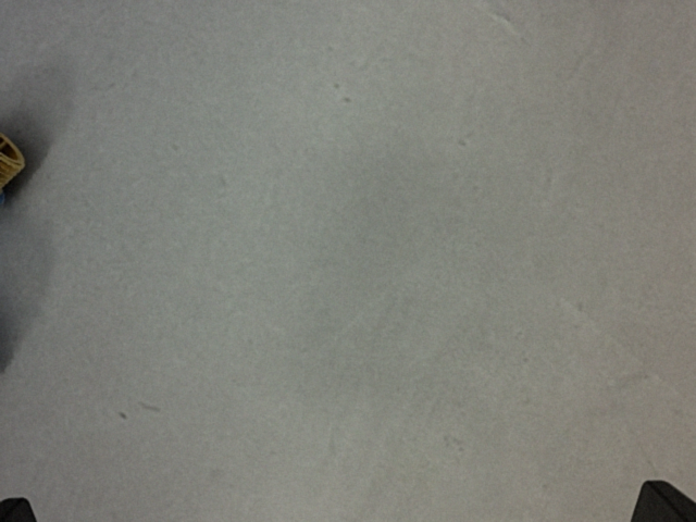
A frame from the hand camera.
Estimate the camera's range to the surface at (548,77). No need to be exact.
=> It's about 20 cm away.
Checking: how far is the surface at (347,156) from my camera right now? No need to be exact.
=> The depth is 21 cm.
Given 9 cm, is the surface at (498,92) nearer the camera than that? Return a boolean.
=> false
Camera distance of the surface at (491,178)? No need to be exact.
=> About 21 cm from the camera.
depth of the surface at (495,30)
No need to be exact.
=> Approximately 21 cm.
